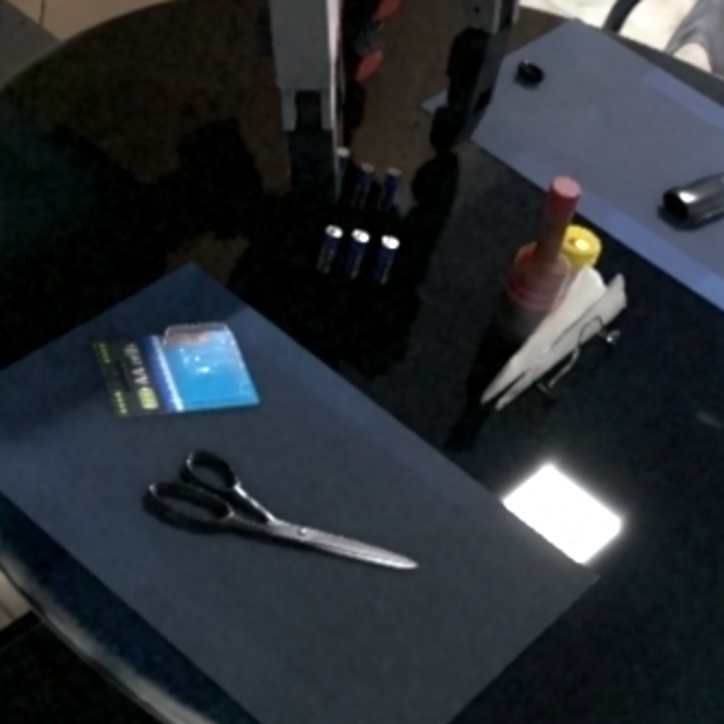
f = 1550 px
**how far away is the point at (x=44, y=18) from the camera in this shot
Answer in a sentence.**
The point at (x=44, y=18) has a depth from the camera of 236 cm.

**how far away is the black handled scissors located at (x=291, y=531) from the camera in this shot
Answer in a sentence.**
The black handled scissors located at (x=291, y=531) has a depth from the camera of 118 cm.

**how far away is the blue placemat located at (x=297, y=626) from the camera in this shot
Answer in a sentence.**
The blue placemat located at (x=297, y=626) has a depth from the camera of 112 cm.

